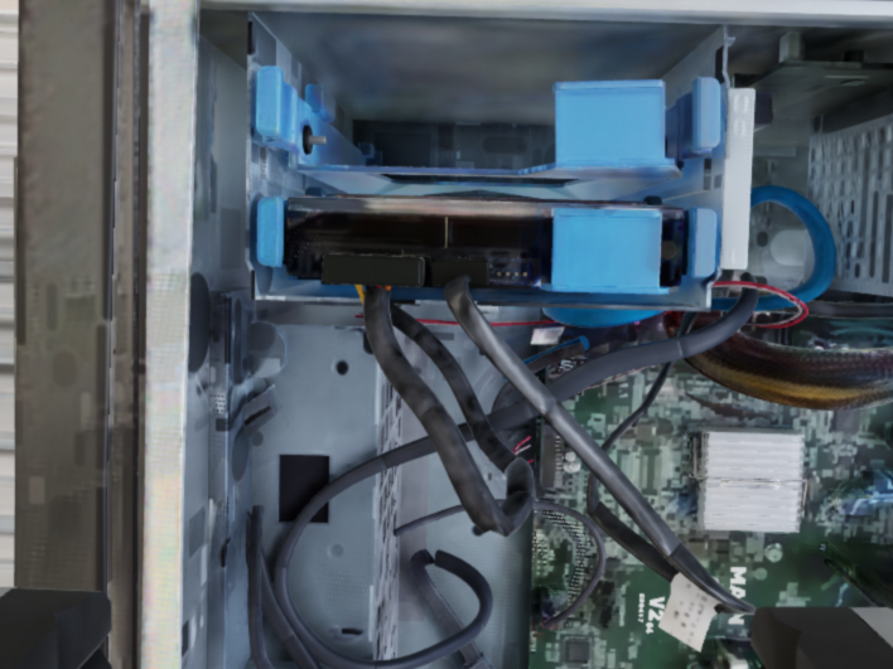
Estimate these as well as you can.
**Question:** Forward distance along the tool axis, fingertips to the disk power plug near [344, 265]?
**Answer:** approx. 8.1 centimetres

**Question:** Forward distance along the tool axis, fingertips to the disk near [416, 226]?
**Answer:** approx. 9.7 centimetres

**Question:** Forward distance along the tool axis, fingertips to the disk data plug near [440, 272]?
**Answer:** approx. 8.3 centimetres

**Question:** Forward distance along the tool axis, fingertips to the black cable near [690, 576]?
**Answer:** approx. 7.1 centimetres

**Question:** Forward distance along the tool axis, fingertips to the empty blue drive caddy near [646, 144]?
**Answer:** approx. 8.8 centimetres

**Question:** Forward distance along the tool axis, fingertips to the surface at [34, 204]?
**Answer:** approx. 7.4 centimetres

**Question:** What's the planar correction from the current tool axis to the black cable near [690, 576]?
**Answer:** 5.4 centimetres right; 2.5 centimetres down

